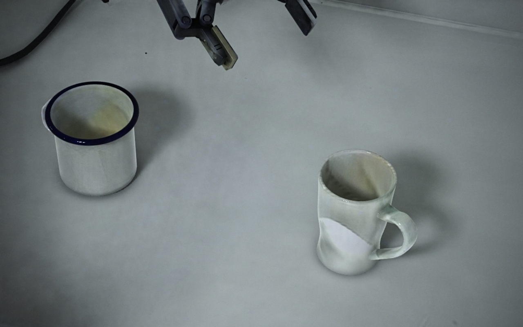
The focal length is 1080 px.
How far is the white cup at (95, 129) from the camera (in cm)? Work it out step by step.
True size ≈ 11.5 cm
Edges: (80, 82), (116, 191)
Size in the image = √((116 − 80)² + (191 − 82)²) = 115 px
Depth = focal length × true size / size in the image = 1080 × 11.5 / 115 = 108.0 cm
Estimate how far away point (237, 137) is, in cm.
116.1
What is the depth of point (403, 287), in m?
1.01
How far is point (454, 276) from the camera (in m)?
1.03
